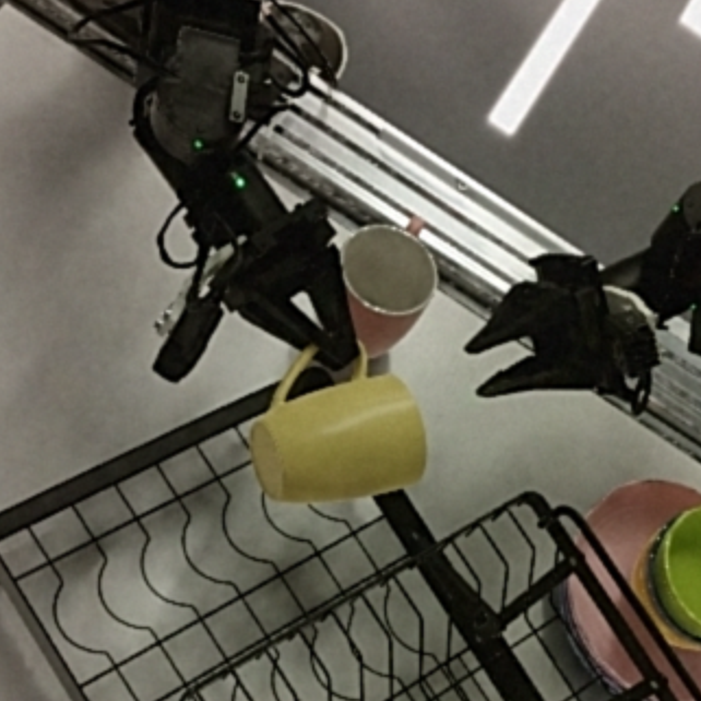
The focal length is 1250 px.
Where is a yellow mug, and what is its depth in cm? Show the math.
Pixel: (348, 448)
Edges: (249, 433), (418, 409)
Span in pixels = √((418 - 249)² + (433 - 409)²) = 171 px
Physical span ≈ 11.7 cm
Distance from the camera = focal length × physical span / span in pixels = 1250 × 11.7 / 171 = 85.5 cm
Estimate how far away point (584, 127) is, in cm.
126.6
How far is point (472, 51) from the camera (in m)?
1.247
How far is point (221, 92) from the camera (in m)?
0.763
